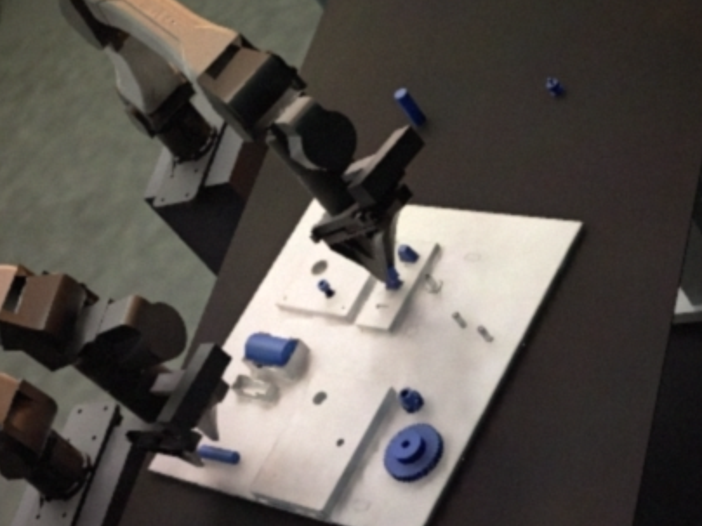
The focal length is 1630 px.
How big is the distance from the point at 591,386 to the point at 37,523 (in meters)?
0.667

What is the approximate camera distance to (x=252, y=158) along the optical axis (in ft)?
6.918

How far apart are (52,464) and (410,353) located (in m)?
0.424

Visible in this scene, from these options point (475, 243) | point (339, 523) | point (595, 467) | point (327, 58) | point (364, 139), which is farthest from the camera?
point (327, 58)

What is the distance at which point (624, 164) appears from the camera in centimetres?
170.3

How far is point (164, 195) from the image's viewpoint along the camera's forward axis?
2.092 m

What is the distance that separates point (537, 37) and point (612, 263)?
1.278 feet

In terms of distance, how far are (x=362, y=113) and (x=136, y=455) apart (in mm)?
498

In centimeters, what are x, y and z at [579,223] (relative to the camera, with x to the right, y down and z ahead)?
(23.5, -4.1, 167.4)

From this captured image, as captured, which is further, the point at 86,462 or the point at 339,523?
the point at 86,462

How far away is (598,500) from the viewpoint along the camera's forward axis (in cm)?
145.6

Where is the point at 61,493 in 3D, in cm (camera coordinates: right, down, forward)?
(-32.2, 25.7, 181.8)

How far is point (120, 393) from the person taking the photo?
1604 millimetres

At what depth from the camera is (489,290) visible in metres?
1.681

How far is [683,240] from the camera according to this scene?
159.5 cm

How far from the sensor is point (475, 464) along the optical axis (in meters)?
1.557

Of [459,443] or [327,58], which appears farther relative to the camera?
[327,58]

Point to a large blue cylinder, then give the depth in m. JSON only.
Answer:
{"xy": [273, 346], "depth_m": 1.750}

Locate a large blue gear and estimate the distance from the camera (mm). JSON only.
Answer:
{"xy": [424, 445], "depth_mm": 1576}
